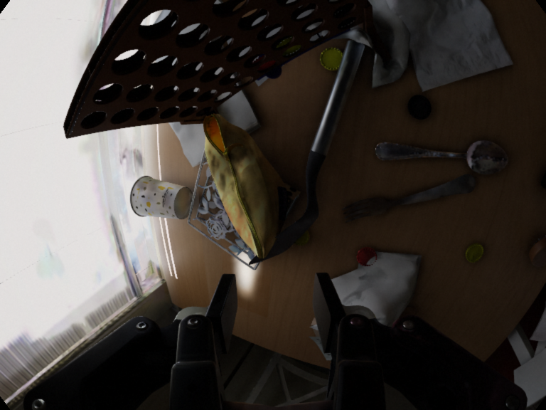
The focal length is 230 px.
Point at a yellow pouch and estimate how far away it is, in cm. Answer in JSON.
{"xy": [266, 198], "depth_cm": 27.9}
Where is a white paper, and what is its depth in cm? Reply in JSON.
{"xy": [437, 31], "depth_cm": 18.0}
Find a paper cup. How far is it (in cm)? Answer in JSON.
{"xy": [148, 192], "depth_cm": 38.6}
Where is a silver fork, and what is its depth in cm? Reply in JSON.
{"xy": [376, 207], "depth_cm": 29.7}
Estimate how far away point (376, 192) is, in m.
0.29
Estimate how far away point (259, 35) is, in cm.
17.4
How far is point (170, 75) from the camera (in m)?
0.16
